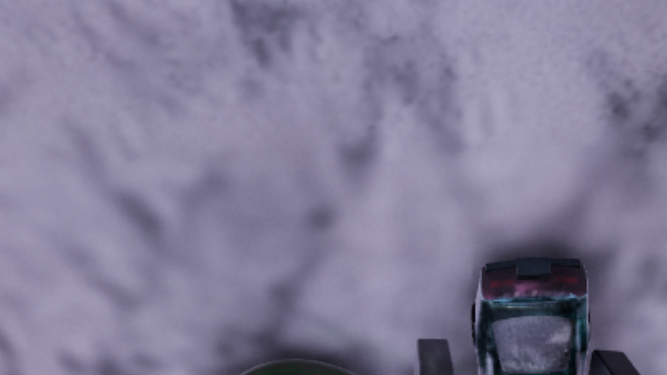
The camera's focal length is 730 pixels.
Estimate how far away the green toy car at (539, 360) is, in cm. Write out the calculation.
Physical span ≈ 2.5 cm
Opposite edges: (477, 360), (586, 360)
Span in the image = 586 − 477 = 109 px
Depth = focal length × physical span / span in the image = 730 × 2.5 / 109 = 16.7 cm
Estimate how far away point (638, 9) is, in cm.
13.3
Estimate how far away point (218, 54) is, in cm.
14.2
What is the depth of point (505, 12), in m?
0.135
